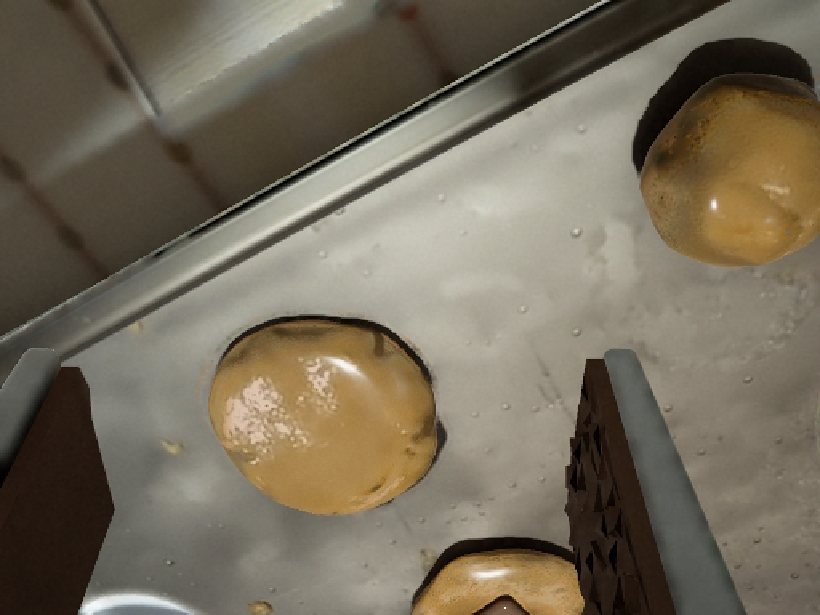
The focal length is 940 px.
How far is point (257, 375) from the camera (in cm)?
24.5
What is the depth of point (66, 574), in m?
0.11
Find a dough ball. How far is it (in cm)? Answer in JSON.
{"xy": [727, 138], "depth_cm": 19.7}
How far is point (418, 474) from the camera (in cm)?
26.4
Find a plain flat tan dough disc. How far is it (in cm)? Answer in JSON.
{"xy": [343, 389], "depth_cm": 24.7}
